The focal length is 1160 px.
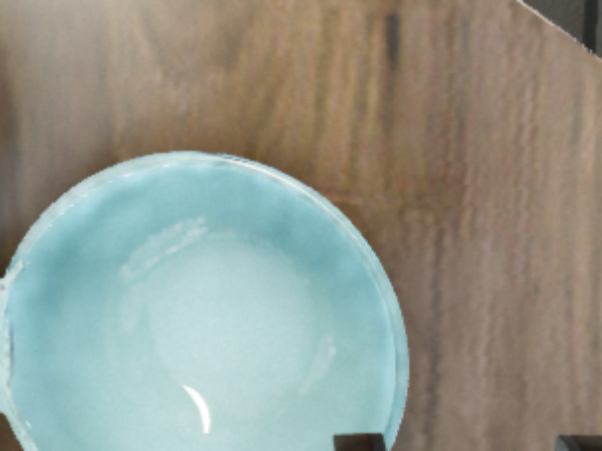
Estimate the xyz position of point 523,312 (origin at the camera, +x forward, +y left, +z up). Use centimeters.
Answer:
(26.9, -5.1, -2.0)

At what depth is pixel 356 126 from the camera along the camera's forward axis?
0.258 metres

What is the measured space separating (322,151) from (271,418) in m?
0.060

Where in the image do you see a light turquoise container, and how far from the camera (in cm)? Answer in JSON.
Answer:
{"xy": [120, 360], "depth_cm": 26.1}

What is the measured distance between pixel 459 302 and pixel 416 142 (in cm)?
3.9

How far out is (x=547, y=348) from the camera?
0.271 meters

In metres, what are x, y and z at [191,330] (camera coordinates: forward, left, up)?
(0.261, 0.025, -0.024)

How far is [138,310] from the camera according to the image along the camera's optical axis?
10.28 inches

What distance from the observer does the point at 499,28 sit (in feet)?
0.839

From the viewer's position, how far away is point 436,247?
265 millimetres

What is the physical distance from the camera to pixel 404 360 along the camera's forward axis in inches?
8.69

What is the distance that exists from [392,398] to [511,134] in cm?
7.1

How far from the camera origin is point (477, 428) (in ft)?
0.899

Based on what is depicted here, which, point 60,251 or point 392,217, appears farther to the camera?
point 392,217

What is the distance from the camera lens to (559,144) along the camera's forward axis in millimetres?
261

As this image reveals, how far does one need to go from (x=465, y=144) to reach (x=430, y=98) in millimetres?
13

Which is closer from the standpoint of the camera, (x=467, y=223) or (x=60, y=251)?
(x=60, y=251)
